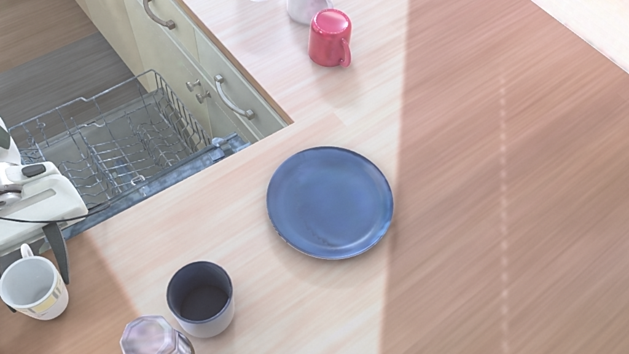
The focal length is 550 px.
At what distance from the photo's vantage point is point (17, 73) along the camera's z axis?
2170 millimetres

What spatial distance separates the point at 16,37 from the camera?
89.23 inches

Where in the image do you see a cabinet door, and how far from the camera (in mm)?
(120, 36), 1916 mm

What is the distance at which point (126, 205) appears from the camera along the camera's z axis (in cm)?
96.4

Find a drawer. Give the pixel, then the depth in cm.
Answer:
[183,27], 130.5 cm

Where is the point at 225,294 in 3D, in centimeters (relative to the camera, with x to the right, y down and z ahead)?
(-13.1, 17.4, 80.5)

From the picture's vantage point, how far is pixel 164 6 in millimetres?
1337

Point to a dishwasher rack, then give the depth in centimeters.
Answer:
[128,174], 131.6 centimeters

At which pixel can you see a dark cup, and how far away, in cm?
(188, 296), 80.1 cm

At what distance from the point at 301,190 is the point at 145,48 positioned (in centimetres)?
103.5

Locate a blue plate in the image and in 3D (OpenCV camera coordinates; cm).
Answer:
(356, 201), at (7.0, 4.1, 90.7)

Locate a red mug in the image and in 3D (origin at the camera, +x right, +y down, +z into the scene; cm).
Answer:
[327, 27], at (2.3, -27.5, 100.7)

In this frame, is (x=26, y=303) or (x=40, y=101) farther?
(x=40, y=101)

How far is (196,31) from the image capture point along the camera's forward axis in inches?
48.97

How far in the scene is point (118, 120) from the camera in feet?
4.790

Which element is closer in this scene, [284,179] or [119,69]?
[284,179]

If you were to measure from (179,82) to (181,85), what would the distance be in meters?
0.013

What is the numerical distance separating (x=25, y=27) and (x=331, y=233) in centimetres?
202.5

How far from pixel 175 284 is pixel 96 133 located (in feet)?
2.737

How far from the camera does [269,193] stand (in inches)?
34.92

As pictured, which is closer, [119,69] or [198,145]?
[198,145]

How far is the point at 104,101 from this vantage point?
2.127 metres

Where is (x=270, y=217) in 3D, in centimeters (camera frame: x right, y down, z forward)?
(-6.9, 6.5, 86.3)
